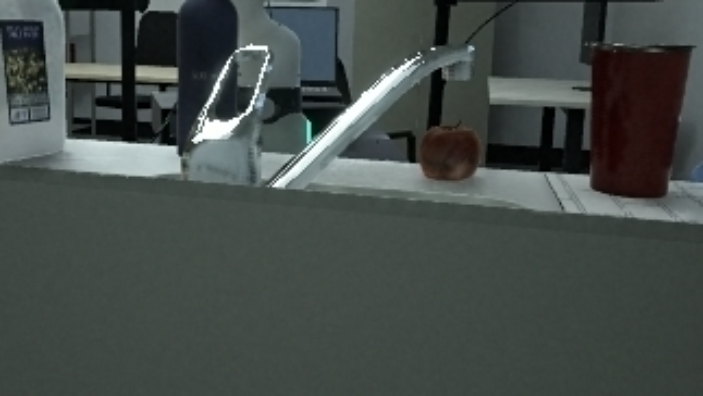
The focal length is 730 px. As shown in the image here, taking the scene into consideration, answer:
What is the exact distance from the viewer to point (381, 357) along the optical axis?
234 mm

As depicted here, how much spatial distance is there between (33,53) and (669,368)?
2.426ft

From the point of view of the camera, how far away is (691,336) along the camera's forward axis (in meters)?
0.216

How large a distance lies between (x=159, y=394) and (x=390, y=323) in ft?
0.280

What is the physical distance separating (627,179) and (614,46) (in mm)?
125

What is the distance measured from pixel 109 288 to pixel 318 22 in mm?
1813

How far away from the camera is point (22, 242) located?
0.814 feet

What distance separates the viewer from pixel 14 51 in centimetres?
74.9

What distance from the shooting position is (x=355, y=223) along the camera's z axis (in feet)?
0.739

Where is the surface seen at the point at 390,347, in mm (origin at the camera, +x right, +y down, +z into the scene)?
(11, 46, 232)

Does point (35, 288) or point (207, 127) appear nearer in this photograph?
point (35, 288)

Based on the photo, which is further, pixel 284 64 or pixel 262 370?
pixel 284 64

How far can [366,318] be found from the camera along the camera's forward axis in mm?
232

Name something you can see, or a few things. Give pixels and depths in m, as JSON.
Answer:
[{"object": "tumbler", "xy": [645, 96], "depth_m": 0.691}, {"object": "tap handle", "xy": [233, 151], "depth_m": 0.399}, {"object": "apple", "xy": [451, 162], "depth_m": 0.765}, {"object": "tap spout", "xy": [331, 142], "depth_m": 0.452}]

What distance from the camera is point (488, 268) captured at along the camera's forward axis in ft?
0.726

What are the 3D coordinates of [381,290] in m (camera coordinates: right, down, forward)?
(0.009, 0.028, 0.229)

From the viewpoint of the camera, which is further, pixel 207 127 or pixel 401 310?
pixel 207 127

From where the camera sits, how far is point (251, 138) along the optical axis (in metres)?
0.411
